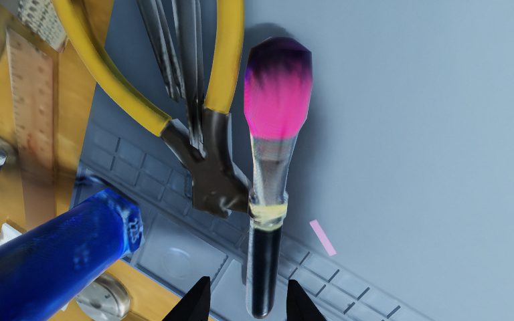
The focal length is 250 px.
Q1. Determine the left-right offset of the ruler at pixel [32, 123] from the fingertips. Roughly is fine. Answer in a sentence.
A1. The left/right gap between the gripper fingers and the ruler measures 12 cm left.

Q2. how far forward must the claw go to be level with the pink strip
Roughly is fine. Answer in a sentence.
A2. Along where the gripper points, the separation between its tips and the pink strip is 1 cm.

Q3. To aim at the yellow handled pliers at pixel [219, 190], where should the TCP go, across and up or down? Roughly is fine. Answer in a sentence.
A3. To face the yellow handled pliers at pixel [219, 190] head-on, the hand should translate 1 cm left and 4 cm up.

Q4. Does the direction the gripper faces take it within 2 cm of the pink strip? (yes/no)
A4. No.

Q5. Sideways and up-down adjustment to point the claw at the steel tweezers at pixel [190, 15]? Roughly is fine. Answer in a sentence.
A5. The in-plane displacement between the gripper axis and the steel tweezers at pixel [190, 15] amounts to 2 cm left and 10 cm up.

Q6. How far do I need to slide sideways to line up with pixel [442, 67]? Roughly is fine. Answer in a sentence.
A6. Centering the tool tip on pixel [442, 67] calls for a sideways translation of 6 cm right.

